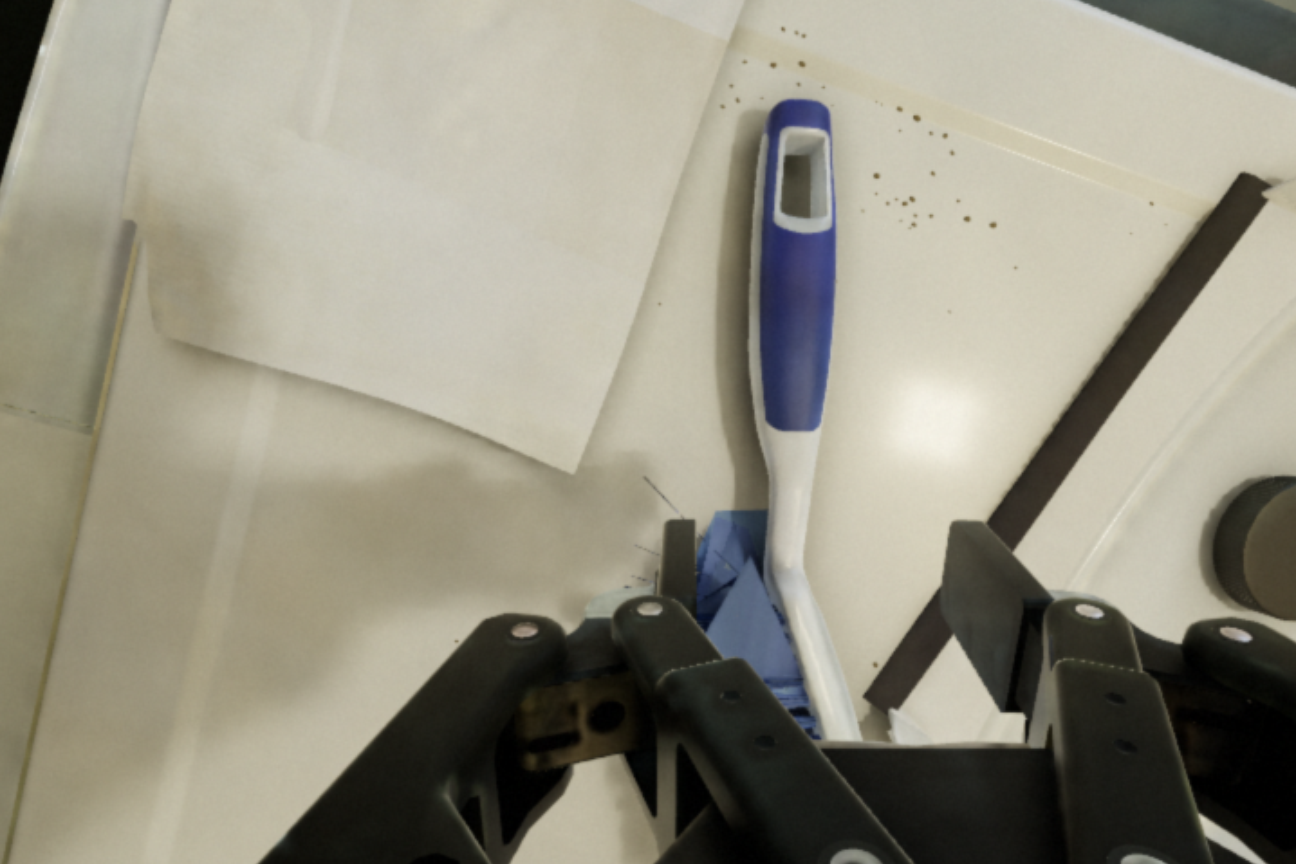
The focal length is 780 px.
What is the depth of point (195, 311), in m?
0.23
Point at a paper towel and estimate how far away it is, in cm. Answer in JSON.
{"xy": [479, 65], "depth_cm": 23.6}
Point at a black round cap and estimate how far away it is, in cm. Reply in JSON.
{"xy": [1260, 540], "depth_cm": 27.3}
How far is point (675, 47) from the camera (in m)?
0.23
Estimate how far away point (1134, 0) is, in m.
0.40
